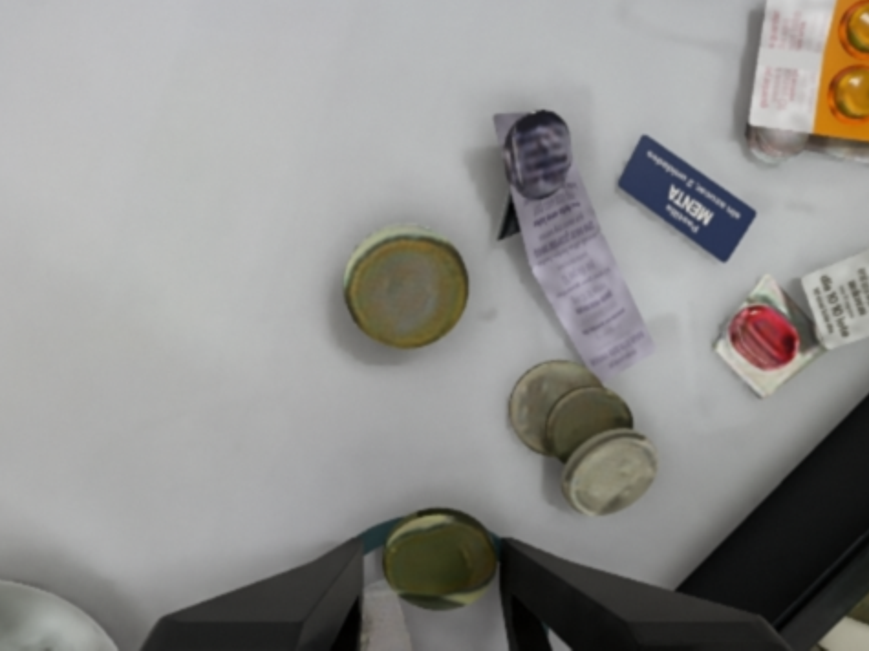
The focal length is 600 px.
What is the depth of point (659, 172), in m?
0.135
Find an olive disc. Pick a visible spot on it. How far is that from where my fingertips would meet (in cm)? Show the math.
Where the fingertips would meet: at (431, 563), depth: about 14.6 cm
Olive disc: at (445, 545), depth: about 14.0 cm
Ahead = object depth - fingertip depth = 14.0 - 14.6 = -0.6 cm
Right of the fingertips: about 0.3 cm
Down from the fingertips: about -0.7 cm
Total distance = sqrt(ahead^2 + right^2 + down^2) = sqrt((-0.6)^2 + 0.3^2 + (-0.7)^2) = 1.0 cm
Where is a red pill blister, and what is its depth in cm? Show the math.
Pixel: (765, 353)
Edges: (733, 369), (800, 309)
Apparent span = sqrt((800 - 733)^2 + (369 - 309)^2) = 90 px
Physical span: about 2.0 cm
Depth = focal length * physical span / apparent span = 600 * 2.0 / 90 = 13.3 cm
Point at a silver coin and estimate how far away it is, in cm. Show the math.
Pixel: (628, 458)
Edges: (574, 508), (645, 437)
Apparent span = sqrt((645 - 574)^2 + (508 - 437)^2) = 100 px
Physical span: about 2.3 cm
Depth = focal length * physical span / apparent span = 600 * 2.3 / 100 = 13.8 cm
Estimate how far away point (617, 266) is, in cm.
13.7
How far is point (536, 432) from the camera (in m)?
0.141
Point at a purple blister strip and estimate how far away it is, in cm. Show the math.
Pixel: (610, 306)
Edges: (515, 113), (618, 372)
Apparent span = sqrt((618 - 515)^2 + (372 - 113)^2) = 279 px
Physical span: about 6.5 cm
Depth = focal length * physical span / apparent span = 600 * 6.5 / 279 = 14.0 cm
